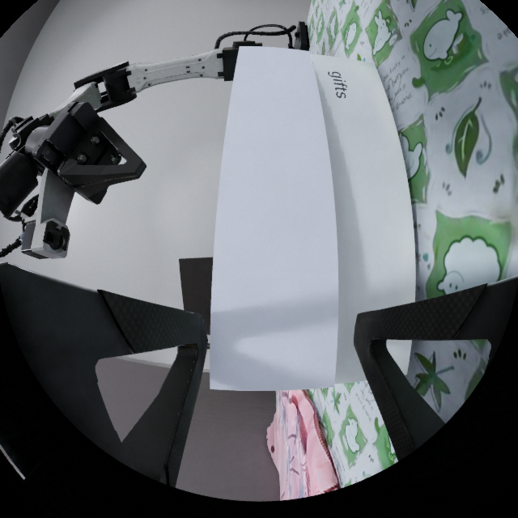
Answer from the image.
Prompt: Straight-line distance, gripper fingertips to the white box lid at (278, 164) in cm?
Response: Approximately 6.7 cm

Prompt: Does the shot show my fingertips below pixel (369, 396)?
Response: No

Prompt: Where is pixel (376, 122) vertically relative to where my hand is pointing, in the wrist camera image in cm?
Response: Up: 10.0 cm

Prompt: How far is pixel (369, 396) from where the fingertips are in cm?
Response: Approximately 10.5 cm

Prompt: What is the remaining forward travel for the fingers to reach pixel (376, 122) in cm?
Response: Approximately 2.4 cm

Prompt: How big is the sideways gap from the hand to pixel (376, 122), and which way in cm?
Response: Right: 5.5 cm

